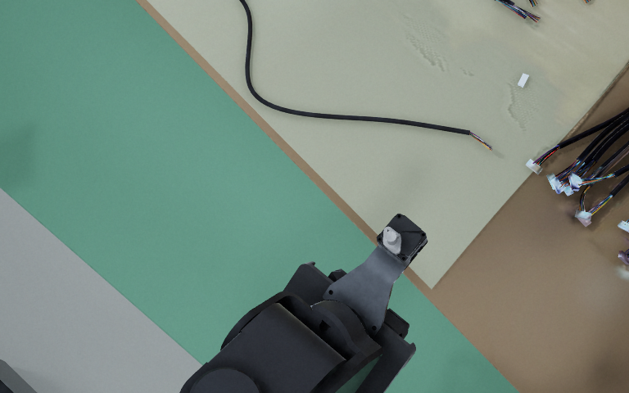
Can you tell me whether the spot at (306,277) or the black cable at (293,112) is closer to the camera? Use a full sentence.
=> The spot at (306,277) and the black cable at (293,112) differ in depth, and the closer of them is the spot at (306,277).
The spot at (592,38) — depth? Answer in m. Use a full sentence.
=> From where the picture was taken, the spot at (592,38) is about 0.947 m away.
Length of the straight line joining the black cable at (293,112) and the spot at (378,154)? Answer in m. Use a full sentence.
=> The distance from the black cable at (293,112) to the spot at (378,154) is 0.096 m.
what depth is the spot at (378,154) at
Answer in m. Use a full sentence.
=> Seen from the camera, the spot at (378,154) lies at a depth of 0.915 m.
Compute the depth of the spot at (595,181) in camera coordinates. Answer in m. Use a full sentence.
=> The photo places the spot at (595,181) at a depth of 0.870 m.
